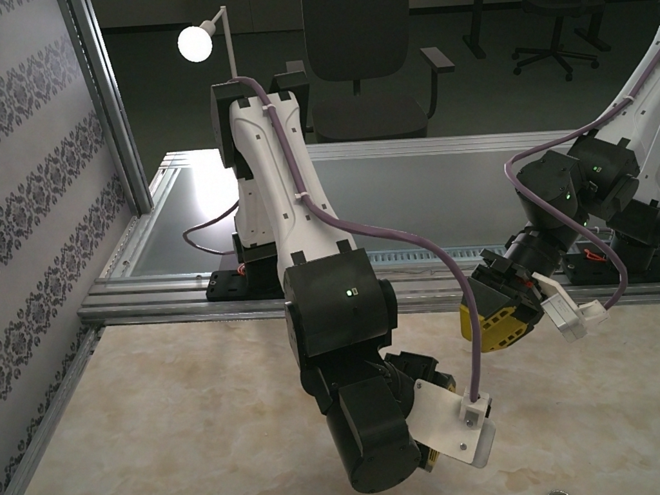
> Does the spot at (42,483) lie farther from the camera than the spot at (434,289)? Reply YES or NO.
NO
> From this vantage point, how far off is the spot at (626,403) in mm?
Somewhere near 662 mm.
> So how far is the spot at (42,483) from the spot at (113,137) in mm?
That's roughly 633 mm.
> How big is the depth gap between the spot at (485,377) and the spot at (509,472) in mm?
It's 110 mm farther away.
